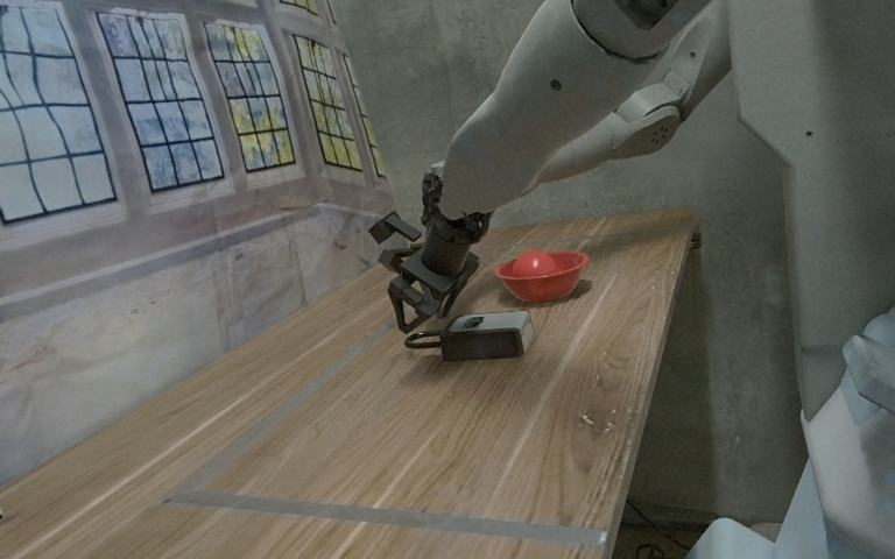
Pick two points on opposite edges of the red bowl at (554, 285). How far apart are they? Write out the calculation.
Real span ≈ 13.0 cm
Opposite edges: (505, 286), (582, 269)
Apparent span = sqrt((582 - 505)^2 + (286 - 269)^2) = 79 px
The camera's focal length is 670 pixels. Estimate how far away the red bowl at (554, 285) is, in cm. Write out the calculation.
Distance = focal length * real span / apparent span = 670 * 13.0 / 79 = 110.3 cm
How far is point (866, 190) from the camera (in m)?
0.88
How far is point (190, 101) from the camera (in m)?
1.14
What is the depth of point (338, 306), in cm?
135.9
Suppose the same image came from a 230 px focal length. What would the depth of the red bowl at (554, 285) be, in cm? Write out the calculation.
Distance = focal length * real span / apparent span = 230 * 13.0 / 79 = 37.8 cm
